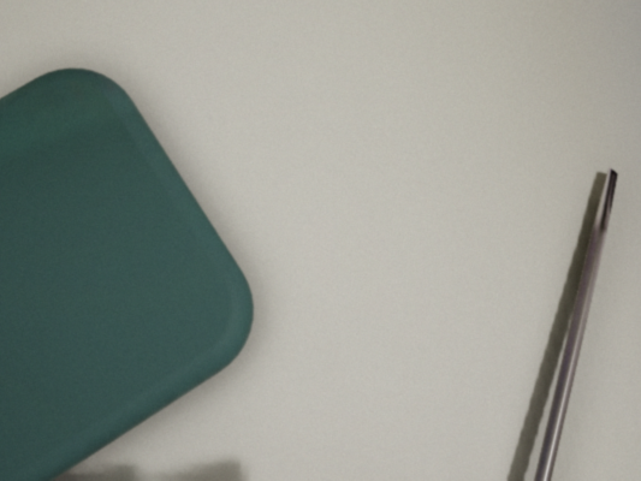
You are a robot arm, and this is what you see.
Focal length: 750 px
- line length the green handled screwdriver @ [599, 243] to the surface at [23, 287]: 0.122 m.
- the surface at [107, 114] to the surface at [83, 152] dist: 0.010 m.
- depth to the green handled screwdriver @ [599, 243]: 0.163 m.
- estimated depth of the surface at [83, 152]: 0.161 m.
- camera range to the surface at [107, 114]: 0.163 m.
